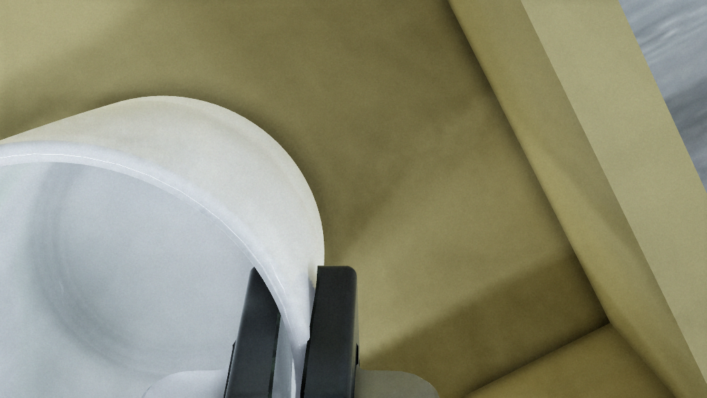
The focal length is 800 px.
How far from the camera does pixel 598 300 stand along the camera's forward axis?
0.708 feet

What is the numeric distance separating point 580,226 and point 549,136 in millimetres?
31

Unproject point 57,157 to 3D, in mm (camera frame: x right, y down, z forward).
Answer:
(-43, -6, 115)

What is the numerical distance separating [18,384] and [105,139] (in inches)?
3.18

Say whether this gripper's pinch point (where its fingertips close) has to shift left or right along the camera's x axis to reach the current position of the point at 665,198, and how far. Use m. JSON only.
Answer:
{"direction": "right", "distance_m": 0.059}

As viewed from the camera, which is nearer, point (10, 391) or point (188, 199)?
point (188, 199)

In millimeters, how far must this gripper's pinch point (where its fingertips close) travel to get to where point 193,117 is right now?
46

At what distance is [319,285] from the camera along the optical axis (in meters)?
0.14

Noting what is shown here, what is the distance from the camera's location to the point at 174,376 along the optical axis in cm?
11.9

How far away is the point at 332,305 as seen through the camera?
13.0 centimetres

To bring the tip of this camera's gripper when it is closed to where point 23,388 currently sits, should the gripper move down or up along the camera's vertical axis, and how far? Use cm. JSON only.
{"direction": "down", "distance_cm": 2.1}

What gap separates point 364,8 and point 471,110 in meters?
0.04

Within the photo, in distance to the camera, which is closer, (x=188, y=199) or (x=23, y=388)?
(x=188, y=199)

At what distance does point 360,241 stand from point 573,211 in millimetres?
58

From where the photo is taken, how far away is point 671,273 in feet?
0.43

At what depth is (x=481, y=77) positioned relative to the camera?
7.97 inches

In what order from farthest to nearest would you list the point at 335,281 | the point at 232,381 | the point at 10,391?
the point at 10,391 → the point at 335,281 → the point at 232,381

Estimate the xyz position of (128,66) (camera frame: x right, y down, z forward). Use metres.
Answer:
(-0.057, -0.033, 0.201)

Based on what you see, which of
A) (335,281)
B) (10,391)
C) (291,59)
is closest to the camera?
(335,281)

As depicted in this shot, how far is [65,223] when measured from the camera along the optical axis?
202 mm

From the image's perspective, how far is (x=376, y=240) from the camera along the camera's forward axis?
21.1 cm

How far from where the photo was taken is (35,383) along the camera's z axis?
0.587 feet

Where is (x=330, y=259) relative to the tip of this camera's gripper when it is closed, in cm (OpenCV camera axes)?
(0.3, -0.5, 6.4)

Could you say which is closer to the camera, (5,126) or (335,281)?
(335,281)

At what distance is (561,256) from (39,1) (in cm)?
14.9

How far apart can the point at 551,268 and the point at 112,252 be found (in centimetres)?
11.5

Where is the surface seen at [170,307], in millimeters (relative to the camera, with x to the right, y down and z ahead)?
(-47, 28, 207)
